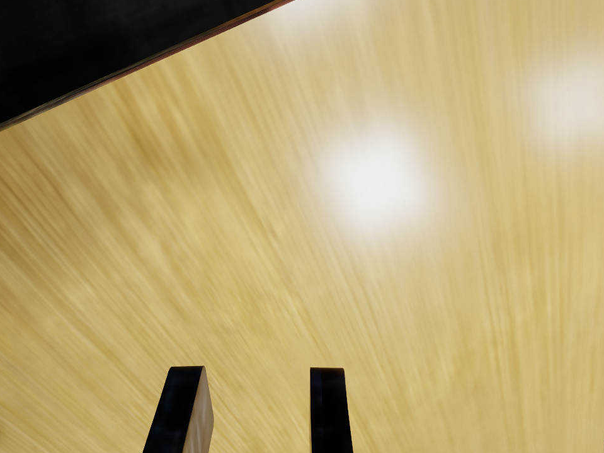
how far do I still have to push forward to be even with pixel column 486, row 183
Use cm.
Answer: 23 cm
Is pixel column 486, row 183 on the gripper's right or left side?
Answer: Right
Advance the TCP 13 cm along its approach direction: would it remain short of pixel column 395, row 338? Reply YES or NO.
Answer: YES
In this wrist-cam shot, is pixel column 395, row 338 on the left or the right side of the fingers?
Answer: Right
